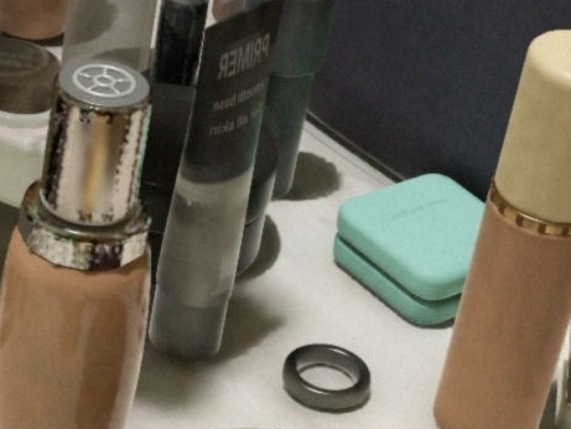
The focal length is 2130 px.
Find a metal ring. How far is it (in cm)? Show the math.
Pixel: (309, 351)
Edges: (283, 365), (370, 386)
Span in pixels = sqrt((370 - 283)**2 + (386 - 365)**2) = 89 px
Real span ~ 2.8 cm
Distance from the camera = focal length * real span / span in pixels = 2130 * 2.8 / 89 = 67.0 cm
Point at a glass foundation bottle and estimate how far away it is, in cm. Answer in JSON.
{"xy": [97, 321], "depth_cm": 56.1}
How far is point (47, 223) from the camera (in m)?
0.549
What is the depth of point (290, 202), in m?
0.758
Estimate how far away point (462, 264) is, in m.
0.710
